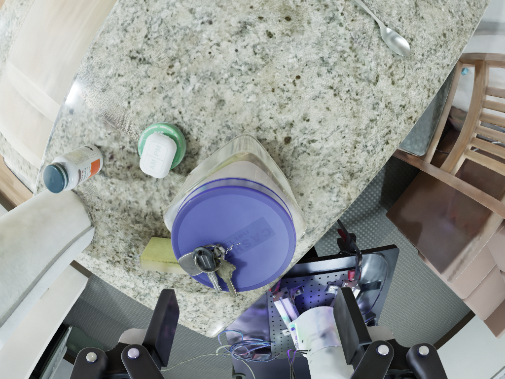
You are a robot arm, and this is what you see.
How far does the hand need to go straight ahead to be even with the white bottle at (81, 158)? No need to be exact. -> It's 8 inches.
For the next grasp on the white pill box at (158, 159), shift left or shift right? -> Should be left.
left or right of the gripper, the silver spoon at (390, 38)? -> Right, judging by the image.
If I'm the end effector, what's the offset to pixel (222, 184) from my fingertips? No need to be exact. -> It needs 1 inch left, 1 inch up and 3 inches forward.
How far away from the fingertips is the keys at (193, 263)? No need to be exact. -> 4 inches from the fingertips.
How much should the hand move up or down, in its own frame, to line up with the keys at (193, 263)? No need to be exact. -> For the arm to point straight at the keys at (193, 263), its up/down shift in the gripper's frame is 2 inches down.
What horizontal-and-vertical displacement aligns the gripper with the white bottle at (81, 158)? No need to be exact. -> 10 inches left and 1 inch up.
